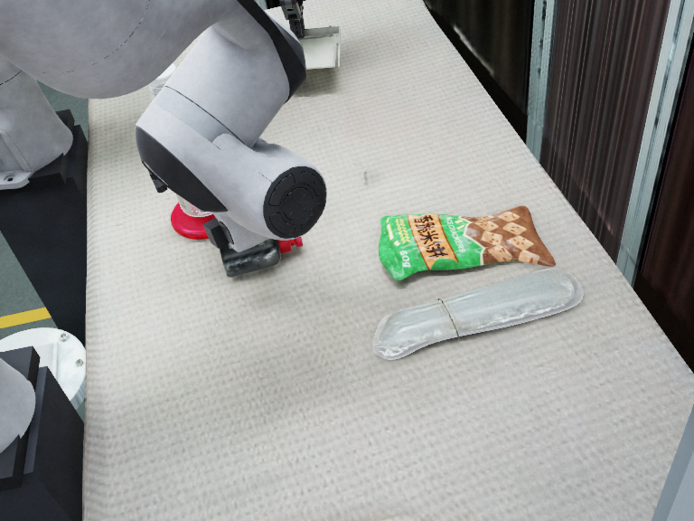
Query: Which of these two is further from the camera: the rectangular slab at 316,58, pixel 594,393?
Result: rectangular slab at 316,58
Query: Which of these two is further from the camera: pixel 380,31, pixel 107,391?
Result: pixel 380,31
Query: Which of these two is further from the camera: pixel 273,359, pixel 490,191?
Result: pixel 490,191
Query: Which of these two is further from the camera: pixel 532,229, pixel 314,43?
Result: pixel 314,43
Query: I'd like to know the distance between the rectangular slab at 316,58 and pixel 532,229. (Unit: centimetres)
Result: 47.4
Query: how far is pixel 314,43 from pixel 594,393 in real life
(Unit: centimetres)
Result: 73.6
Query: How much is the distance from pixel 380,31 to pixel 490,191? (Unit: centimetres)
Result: 47.1
